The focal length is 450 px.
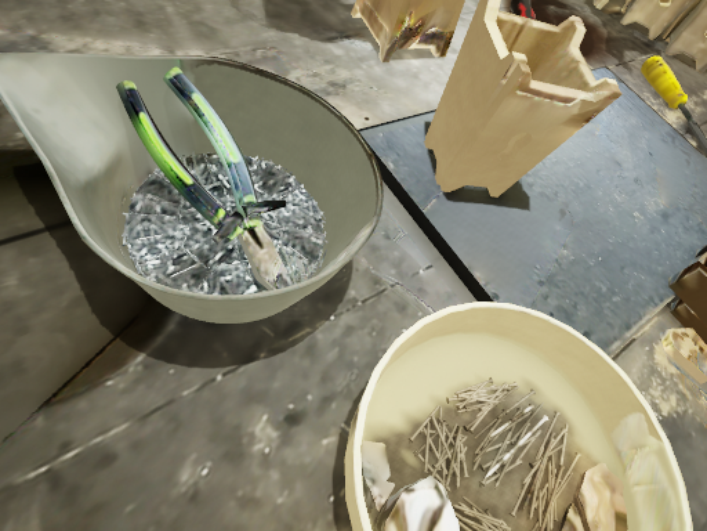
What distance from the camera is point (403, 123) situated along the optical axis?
21.44 inches

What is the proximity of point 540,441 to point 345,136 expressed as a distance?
1.004ft

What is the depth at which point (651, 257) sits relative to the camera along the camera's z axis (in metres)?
0.55

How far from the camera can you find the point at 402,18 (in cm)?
58.6

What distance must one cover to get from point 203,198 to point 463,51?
0.29 meters

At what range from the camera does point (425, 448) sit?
347 millimetres

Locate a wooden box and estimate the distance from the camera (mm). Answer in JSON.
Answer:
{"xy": [526, 105], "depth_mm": 395}

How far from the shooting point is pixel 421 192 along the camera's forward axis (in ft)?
1.62

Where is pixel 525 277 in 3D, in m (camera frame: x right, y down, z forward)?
(0.179, 0.012, 0.472)

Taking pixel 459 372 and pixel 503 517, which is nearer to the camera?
pixel 503 517

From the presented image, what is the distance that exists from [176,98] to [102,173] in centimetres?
9.1

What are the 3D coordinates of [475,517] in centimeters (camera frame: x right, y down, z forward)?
(8.9, 18.4, 33.2)

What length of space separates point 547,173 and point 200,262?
17.29 inches

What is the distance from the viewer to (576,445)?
0.38 metres

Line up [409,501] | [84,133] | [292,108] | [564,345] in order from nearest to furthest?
[409,501] < [84,133] < [564,345] < [292,108]

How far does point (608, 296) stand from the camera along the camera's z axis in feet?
1.62

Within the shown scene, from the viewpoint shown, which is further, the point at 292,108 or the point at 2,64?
the point at 292,108

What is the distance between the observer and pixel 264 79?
1.308 feet
